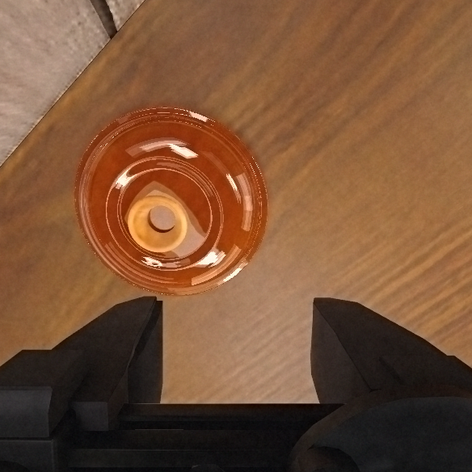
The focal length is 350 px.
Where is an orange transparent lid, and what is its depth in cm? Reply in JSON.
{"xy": [174, 208], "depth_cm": 13.5}
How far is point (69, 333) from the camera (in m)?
0.188
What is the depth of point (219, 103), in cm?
14.7
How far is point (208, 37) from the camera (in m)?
0.140
